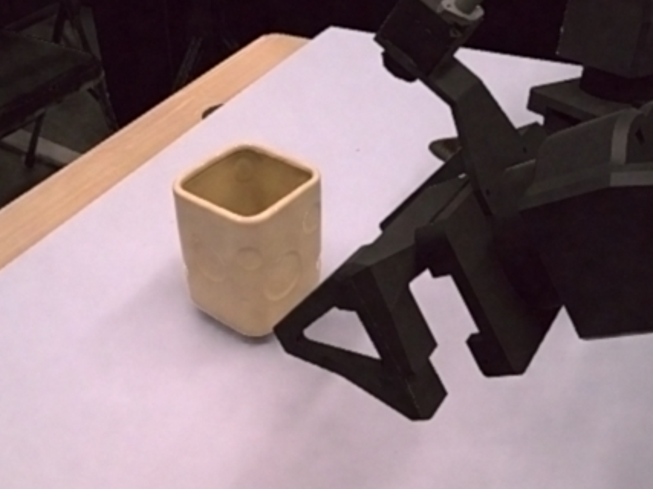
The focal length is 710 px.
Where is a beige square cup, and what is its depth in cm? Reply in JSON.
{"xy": [274, 242], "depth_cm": 45.9}
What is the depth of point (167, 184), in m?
0.688
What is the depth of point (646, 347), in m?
0.483
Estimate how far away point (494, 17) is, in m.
1.517
